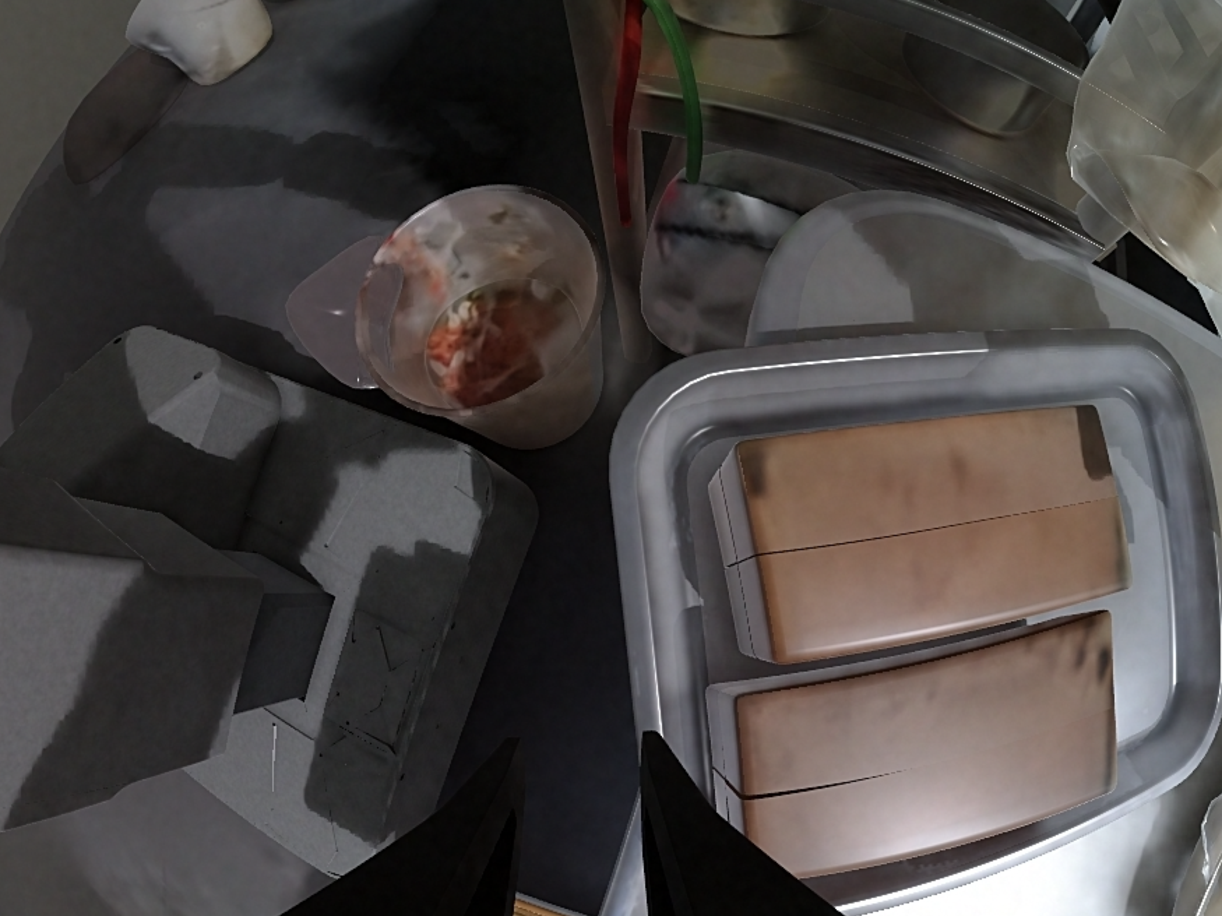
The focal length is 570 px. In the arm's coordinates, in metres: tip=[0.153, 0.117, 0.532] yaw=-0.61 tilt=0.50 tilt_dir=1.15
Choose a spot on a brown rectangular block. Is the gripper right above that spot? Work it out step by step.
Brown rectangular block: pixel (858, 619)
Going straight down, the gripper lands at: (650, 606)
Gap right in the image ≈ 0.064 m
Gap up in the image ≈ 0.026 m (as if seen from straight overhead; perspective puts the point's pixel below the landing spot)
Image right, in the arm's axes = (cos(yaw), sin(yaw)) = (cos(-0.61), sin(-0.61)) = (0.820, -0.573)
Image up, in the arm's axes = (-sin(yaw), cos(yaw)) = (0.573, 0.820)
Move = gap right × image right + gap up × image up = 0.064 × (0.820, -0.573) + 0.026 × (0.573, 0.820) = (0.067, -0.015) m
Target = tip + move = (0.153, 0.117) + (0.067, -0.015) = (0.220, 0.102) m
Distance to move = √(0.067² + (-0.015)²) = 0.069 m
Lined up (within 0.02 m)? 0.069 ≥ 0.02, so no
